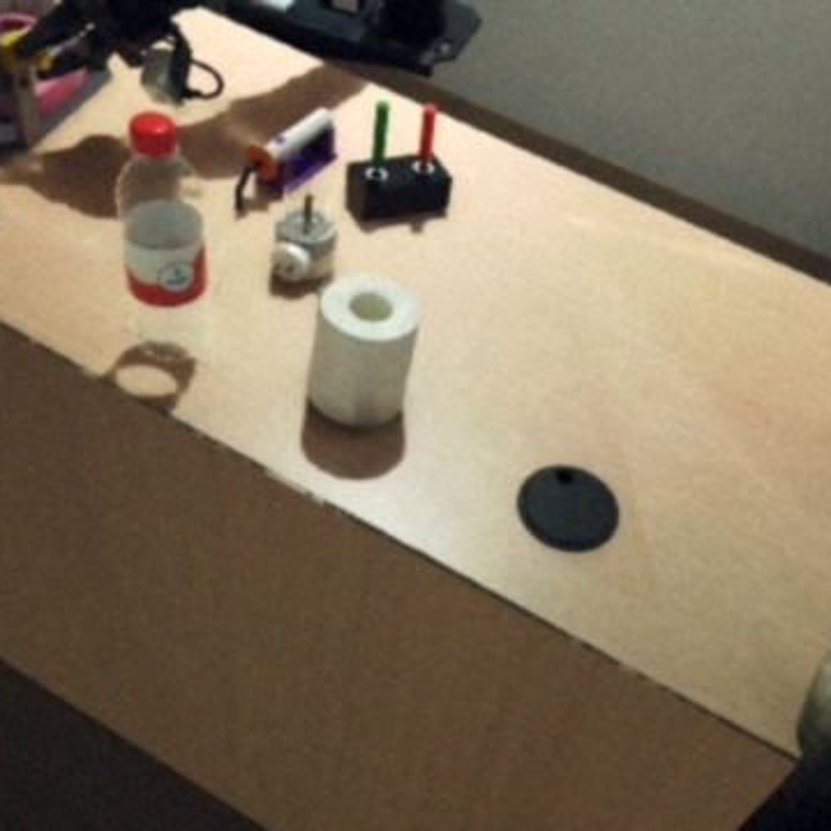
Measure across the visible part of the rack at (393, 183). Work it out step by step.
True size ~ 11.2 cm
Edge pixels: (344, 193), (452, 179)
Apparent size = sqrt((452 - 344)**2 + (193 - 179)**2) = 109 px
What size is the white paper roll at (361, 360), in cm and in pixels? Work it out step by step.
True size ~ 12.0 cm
Edge pixels: (352, 424), (373, 277)
Apparent size = sqrt((373 - 352)**2 + (424 - 277)**2) = 148 px
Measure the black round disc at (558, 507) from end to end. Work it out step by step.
True size ~ 7.0 cm
Edge pixels: (526, 507), (611, 507)
Apparent size = 611 - 526 = 85 px
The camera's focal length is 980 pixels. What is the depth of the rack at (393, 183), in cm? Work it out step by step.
Distance = focal length * true size / apparent size = 980 * 11.2 / 109 = 100.7 cm
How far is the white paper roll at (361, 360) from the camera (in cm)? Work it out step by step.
Distance = focal length * true size / apparent size = 980 * 12.0 / 148 = 79.5 cm
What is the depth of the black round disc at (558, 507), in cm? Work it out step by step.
Distance = focal length * true size / apparent size = 980 * 7.0 / 85 = 80.7 cm
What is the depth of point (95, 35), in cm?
92.5
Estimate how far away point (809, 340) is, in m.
0.99
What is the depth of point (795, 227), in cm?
231.7
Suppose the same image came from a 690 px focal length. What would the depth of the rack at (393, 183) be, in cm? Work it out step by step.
Distance = focal length * true size / apparent size = 690 * 11.2 / 109 = 70.9 cm
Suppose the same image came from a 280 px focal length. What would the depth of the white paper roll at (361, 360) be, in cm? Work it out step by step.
Distance = focal length * true size / apparent size = 280 * 12.0 / 148 = 22.7 cm
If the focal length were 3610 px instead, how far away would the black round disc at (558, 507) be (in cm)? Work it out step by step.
Distance = focal length * true size / apparent size = 3610 * 7.0 / 85 = 297.3 cm
